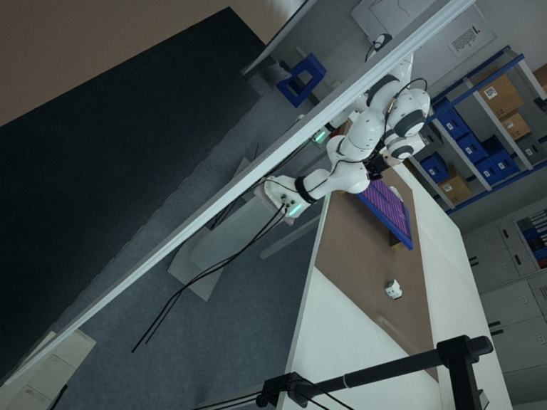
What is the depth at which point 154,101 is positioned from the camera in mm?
2309

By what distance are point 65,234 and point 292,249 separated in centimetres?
149.7

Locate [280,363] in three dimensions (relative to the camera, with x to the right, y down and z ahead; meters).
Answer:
(0.042, 0.884, 1.925)

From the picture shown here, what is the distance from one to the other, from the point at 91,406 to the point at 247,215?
3.016 feet

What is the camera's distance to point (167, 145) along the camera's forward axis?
2.18m

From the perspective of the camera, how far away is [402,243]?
1.80 metres

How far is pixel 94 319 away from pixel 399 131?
4.408ft

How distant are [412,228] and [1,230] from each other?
2.19 meters

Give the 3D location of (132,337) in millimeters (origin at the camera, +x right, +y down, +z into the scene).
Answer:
(-591, 555, 1449)

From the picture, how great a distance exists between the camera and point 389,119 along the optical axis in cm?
110.8

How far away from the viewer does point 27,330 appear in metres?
1.21

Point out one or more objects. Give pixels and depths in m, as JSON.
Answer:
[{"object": "white circuit breaker", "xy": [393, 284], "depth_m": 1.577}, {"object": "board", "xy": [399, 243], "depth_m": 1.833}, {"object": "purple striped cloth", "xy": [397, 214], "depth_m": 1.902}]

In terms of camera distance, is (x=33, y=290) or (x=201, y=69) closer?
(x=33, y=290)

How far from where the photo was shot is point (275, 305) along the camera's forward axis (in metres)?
2.13

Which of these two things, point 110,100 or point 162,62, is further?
point 162,62

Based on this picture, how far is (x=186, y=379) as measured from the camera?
1513 mm

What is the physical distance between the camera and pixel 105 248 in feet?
5.12

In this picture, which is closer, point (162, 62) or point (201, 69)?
point (162, 62)
